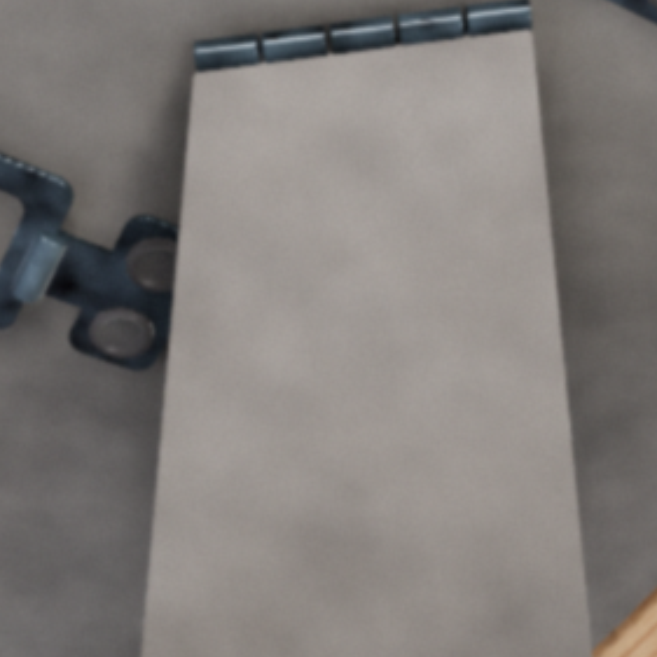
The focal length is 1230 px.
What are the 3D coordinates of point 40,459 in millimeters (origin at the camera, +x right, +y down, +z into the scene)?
(-30, 14, 133)

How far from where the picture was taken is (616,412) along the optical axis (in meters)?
0.131

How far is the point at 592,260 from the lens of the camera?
11.8cm

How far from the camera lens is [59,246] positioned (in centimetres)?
11.2

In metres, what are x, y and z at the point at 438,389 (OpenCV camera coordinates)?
(0.009, 0.005, 0.101)

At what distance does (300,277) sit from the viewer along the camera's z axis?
0.101m

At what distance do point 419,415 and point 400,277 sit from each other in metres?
0.011

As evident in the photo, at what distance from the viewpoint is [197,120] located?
101mm

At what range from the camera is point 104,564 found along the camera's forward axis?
0.474 feet

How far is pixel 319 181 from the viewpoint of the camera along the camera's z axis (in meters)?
0.101

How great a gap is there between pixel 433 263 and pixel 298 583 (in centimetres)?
2.9

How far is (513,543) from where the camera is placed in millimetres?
101

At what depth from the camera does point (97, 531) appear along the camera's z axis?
0.141m

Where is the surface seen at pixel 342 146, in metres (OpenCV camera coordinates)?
(0.001, -0.015, 0.101)
